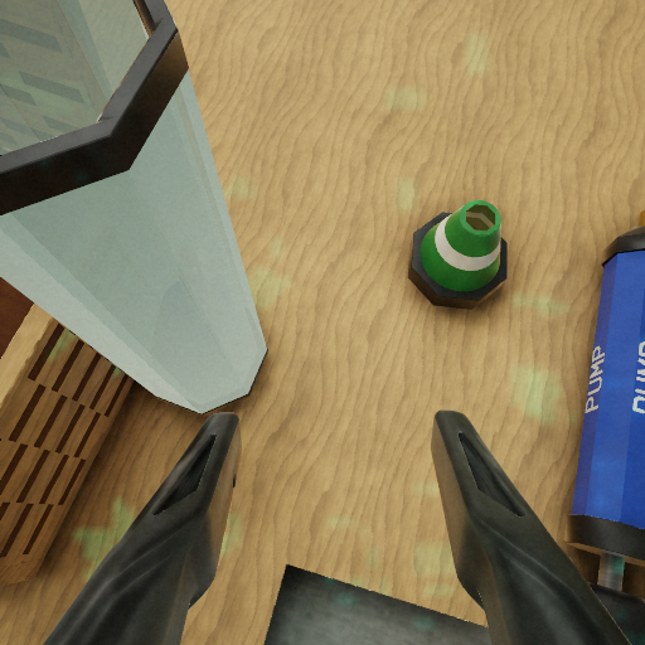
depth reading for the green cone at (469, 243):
169 mm.
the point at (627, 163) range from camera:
215 mm.
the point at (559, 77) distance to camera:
229 mm.
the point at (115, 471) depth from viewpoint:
174 mm.
